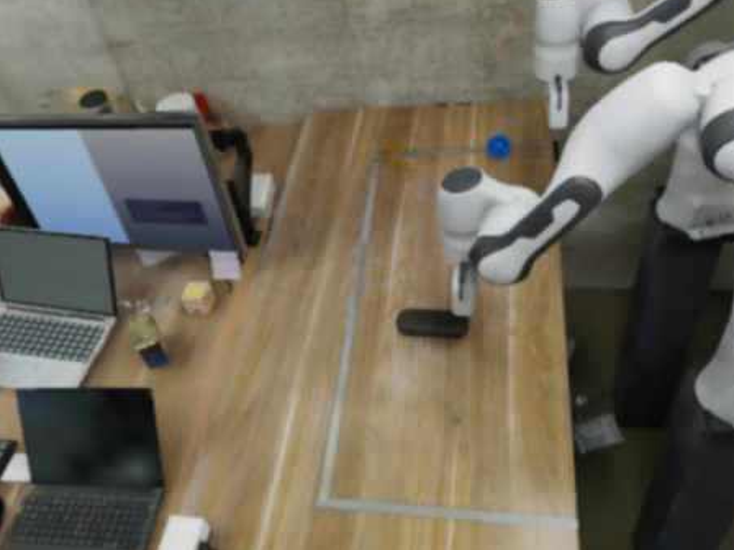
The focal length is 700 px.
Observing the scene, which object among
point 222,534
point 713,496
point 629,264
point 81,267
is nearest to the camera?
point 222,534

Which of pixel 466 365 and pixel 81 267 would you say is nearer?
pixel 466 365

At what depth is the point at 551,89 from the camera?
137.2cm

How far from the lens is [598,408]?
233.0cm

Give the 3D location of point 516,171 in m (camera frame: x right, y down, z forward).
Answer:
(0.398, -0.276, 1.866)

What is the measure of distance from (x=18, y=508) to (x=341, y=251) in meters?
0.90

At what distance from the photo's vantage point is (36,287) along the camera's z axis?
1.79 metres

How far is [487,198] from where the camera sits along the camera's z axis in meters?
1.15

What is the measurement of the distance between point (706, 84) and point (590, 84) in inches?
46.21

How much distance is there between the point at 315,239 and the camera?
1802 millimetres

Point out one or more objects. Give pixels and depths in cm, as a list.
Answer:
- beige patterned cube (199, 293): 171.2 cm
- silver laptop (7, 338): 176.6 cm
- white power box (182, 536): 127.1 cm
- black laptop (71, 446): 143.6 cm
- black glasses case (441, 320): 152.7 cm

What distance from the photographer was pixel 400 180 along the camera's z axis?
190.8cm

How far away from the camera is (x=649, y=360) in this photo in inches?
78.44

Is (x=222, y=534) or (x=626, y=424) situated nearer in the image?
(x=222, y=534)

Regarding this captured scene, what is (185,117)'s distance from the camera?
1.48 meters

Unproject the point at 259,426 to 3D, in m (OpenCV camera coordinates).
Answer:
(-0.222, 0.313, 1.456)

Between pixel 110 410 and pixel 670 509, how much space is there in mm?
1225

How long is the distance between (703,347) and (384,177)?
132.4cm
